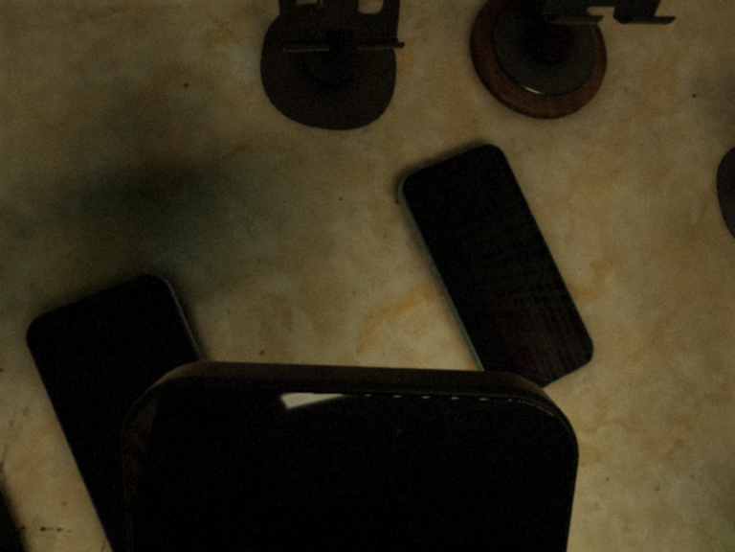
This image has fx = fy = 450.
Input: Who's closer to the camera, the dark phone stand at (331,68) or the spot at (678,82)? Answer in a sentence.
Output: From the camera's viewpoint, the closer of the dark phone stand at (331,68) and the spot at (678,82) is the dark phone stand at (331,68).
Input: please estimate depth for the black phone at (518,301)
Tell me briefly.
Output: The black phone at (518,301) sits 10.4in from the camera.
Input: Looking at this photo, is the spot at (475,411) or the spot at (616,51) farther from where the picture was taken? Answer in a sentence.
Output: Between the spot at (475,411) and the spot at (616,51), the greater distance from the camera belongs to the spot at (616,51).
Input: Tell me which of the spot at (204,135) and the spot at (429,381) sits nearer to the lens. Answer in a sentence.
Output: Of the spot at (204,135) and the spot at (429,381), nearest the camera position is the spot at (429,381).
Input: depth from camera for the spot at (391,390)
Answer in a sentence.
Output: The camera sees the spot at (391,390) at a depth of 2.6in.
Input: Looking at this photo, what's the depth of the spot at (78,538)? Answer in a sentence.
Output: In this image, the depth of the spot at (78,538) is roughly 8.8in.
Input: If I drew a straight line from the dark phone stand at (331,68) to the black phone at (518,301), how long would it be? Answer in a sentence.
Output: A straight line from the dark phone stand at (331,68) to the black phone at (518,301) would be 7.0in long.
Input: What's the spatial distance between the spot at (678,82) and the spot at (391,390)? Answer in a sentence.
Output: The distance of the spot at (678,82) from the spot at (391,390) is about 14.2in.
